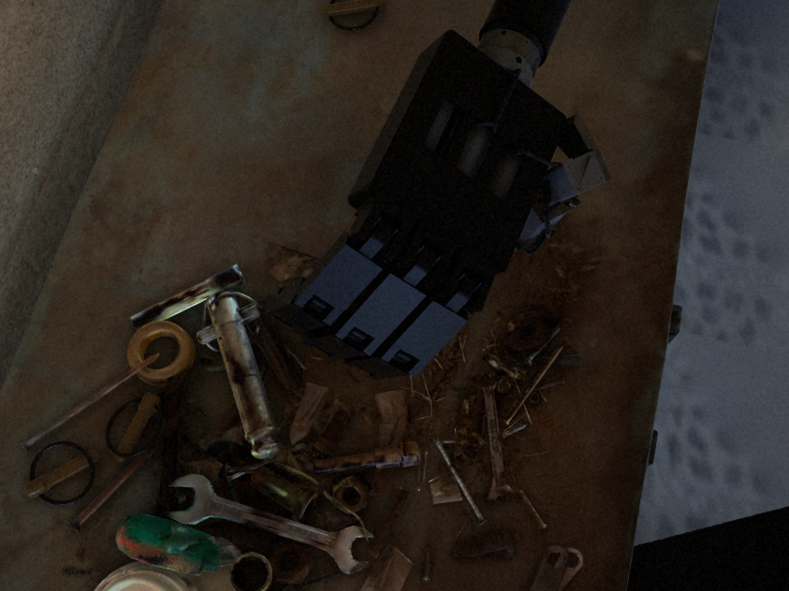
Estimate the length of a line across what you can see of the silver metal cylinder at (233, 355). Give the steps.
Actual size ~ 12.1 cm
Edge pixels: (224, 290), (246, 440)
Apparent size = sqrt((246 - 224)**2 + (440 - 290)**2) = 152 px
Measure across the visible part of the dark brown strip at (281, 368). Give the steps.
Actual size ~ 5.9 cm
Edge pixels: (258, 330), (295, 391)
Apparent size = sqrt((295 - 258)**2 + (391 - 330)**2) = 71 px
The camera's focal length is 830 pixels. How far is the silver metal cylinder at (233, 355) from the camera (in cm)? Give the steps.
Depth = focal length * actual size / apparent size = 830 * 12.1 / 152 = 66.1 cm
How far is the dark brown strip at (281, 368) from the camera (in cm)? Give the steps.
Depth = focal length * actual size / apparent size = 830 * 5.9 / 71 = 69.0 cm
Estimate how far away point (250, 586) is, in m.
0.594
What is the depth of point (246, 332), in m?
0.663
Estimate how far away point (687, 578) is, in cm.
154.5
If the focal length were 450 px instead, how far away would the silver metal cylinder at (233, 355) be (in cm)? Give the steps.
Depth = focal length * actual size / apparent size = 450 * 12.1 / 152 = 35.8 cm
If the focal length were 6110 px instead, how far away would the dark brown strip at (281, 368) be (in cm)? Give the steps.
Depth = focal length * actual size / apparent size = 6110 * 5.9 / 71 = 507.7 cm
